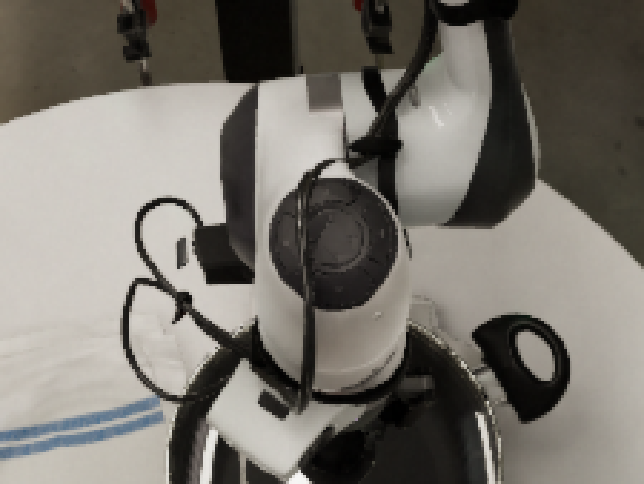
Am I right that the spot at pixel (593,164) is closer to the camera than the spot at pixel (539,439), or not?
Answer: No
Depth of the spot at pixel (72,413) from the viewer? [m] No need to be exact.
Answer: 1.4
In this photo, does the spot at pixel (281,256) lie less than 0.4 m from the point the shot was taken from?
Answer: No
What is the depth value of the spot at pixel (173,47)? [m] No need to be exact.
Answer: 2.3
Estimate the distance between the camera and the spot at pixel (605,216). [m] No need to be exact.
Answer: 2.2
